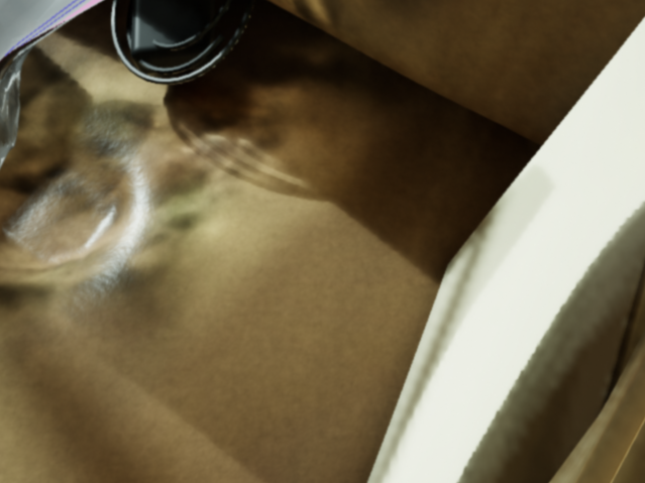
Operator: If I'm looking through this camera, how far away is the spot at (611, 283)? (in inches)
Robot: Estimated at 6.9 inches.
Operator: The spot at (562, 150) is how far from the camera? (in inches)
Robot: Looks like 10.9 inches.
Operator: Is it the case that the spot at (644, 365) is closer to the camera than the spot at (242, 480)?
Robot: Yes.
